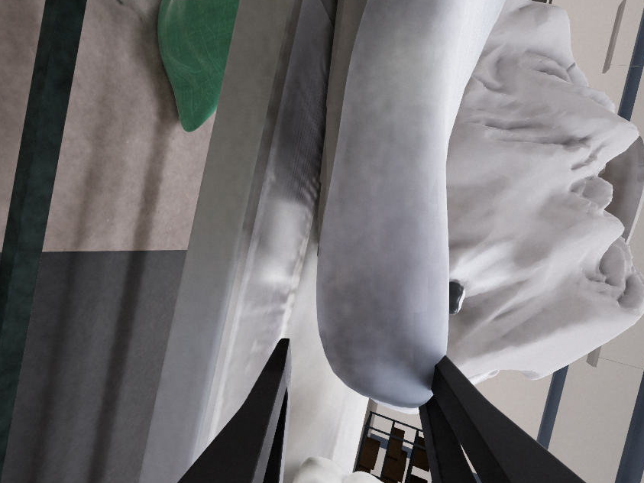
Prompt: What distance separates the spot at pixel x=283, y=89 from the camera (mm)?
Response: 199

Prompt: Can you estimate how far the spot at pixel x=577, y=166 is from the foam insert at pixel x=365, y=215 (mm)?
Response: 440

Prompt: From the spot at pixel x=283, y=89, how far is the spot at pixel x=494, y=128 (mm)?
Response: 338

